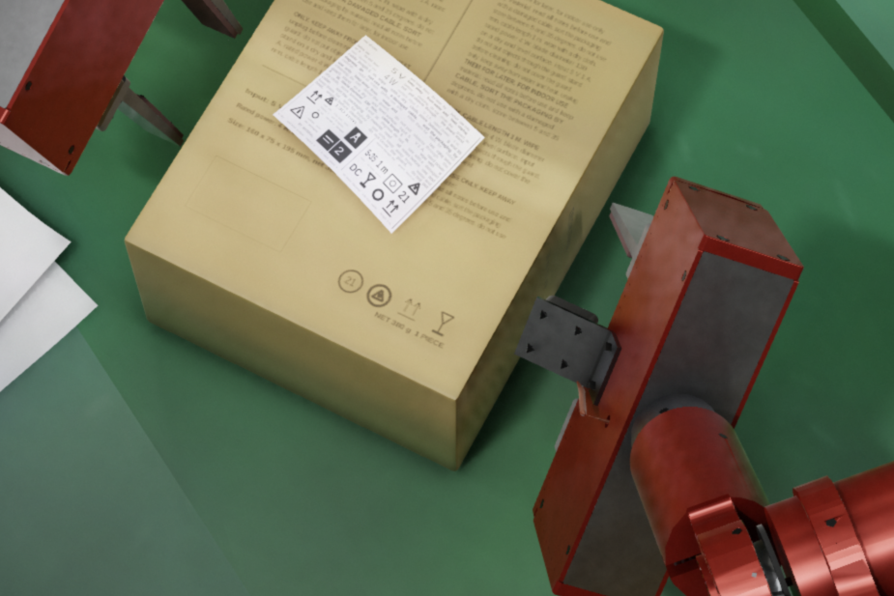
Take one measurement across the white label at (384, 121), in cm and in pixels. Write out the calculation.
Actual size ~ 6.1 cm
Opposite edges: (334, 172), (424, 82)
Size in the image = sqrt((424 - 334)**2 + (172 - 82)**2) = 127 px
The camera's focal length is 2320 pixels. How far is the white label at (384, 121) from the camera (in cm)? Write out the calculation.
Distance from the camera = focal length * actual size / size in the image = 2320 * 6.1 / 127 = 111.4 cm
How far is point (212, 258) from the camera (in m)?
1.05
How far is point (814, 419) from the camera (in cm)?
111.0
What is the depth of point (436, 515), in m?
1.10
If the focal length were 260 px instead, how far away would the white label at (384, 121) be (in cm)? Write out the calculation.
Distance from the camera = focal length * actual size / size in the image = 260 * 6.1 / 127 = 12.5 cm
